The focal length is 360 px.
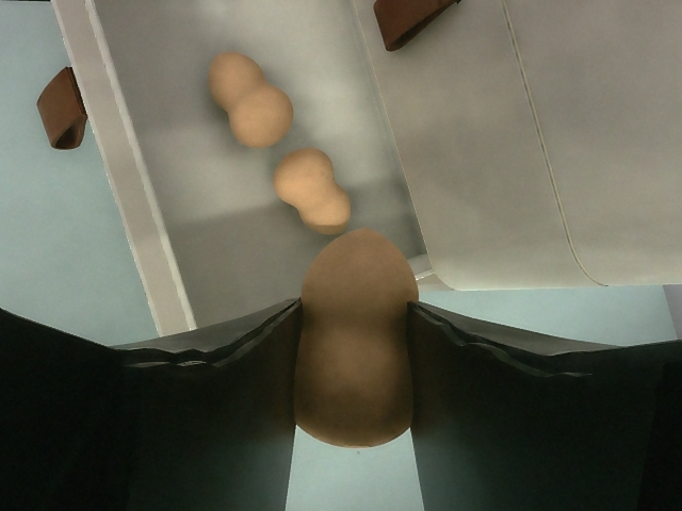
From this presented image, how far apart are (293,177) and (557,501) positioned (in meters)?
0.191

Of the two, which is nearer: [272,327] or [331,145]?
[272,327]

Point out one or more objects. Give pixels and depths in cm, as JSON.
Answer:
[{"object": "beige makeup sponge", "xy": [352, 406], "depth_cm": 7.9}]

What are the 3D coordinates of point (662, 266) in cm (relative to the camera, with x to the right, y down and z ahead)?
(10.2, 0.4, 11.4)

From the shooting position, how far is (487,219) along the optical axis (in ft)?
0.524

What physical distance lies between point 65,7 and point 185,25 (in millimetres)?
98

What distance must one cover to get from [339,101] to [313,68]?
28mm

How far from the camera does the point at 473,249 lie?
171 millimetres

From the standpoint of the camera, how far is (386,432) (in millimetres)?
83

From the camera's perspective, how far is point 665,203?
0.106 m

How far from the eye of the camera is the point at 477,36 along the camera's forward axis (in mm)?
140

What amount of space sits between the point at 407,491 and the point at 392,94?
0.897 ft

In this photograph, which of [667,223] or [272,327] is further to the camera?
[667,223]

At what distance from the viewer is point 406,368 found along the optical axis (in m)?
0.086

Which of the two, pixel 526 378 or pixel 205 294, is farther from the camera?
pixel 205 294

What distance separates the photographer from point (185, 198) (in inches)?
8.15

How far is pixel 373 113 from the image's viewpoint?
276 millimetres

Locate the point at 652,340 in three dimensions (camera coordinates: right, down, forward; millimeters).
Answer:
(396, 108, 456)
